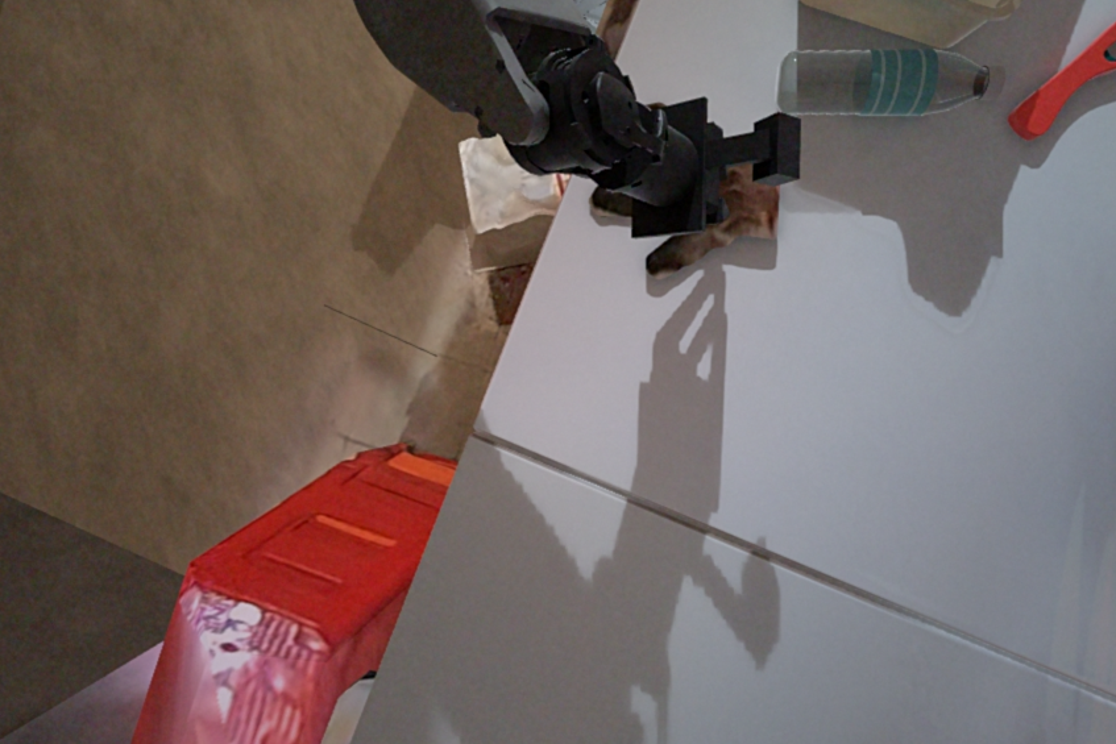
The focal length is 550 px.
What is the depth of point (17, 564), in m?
1.355
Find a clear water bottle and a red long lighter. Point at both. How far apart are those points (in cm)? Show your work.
Clear water bottle: pixel (896, 75), depth ≈ 48.8 cm
Red long lighter: pixel (1045, 100), depth ≈ 51.8 cm
Offset across the image ≈ 15.6 cm
Depth offset = 51.8 - 48.8 = 3.0 cm
Straight-line distance = sqrt(offset across the image^2 + depth offset^2) = sqrt(15.6^2 + 3.0^2) = 15.9 cm
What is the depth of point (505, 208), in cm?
124.1
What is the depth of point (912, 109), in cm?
50.8
